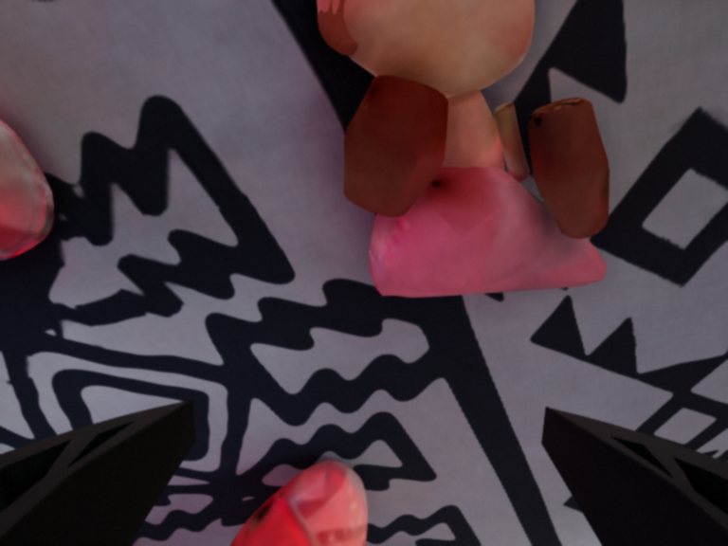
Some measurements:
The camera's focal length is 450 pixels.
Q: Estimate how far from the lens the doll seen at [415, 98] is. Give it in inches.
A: 3.8 in
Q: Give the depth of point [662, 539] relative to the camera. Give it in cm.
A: 7.5 cm
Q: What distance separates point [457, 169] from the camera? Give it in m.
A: 0.117 m
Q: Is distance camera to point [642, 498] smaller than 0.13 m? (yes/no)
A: Yes
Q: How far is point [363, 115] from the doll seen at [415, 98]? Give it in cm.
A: 1.2 cm
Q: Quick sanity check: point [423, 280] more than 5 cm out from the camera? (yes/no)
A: Yes
